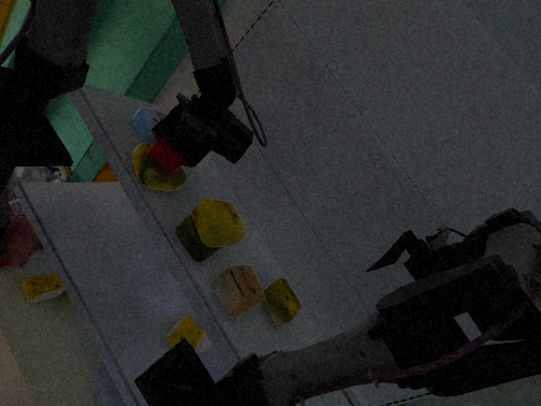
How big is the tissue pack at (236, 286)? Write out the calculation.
Physical size ~ 10.3 cm
Endpoints: (227, 268), (248, 310)
Size in the image = sqrt((248 - 227)**2 + (310 - 268)**2) = 47 px
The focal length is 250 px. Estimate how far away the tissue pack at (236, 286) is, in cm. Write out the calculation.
Depth = focal length * physical size / size in the image = 250 * 10.3 / 47 = 54.8 cm
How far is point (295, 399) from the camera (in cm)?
32.2
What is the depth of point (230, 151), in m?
0.480
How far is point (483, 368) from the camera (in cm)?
22.0
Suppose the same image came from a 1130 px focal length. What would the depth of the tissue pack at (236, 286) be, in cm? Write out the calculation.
Depth = focal length * physical size / size in the image = 1130 * 10.3 / 47 = 247.6 cm
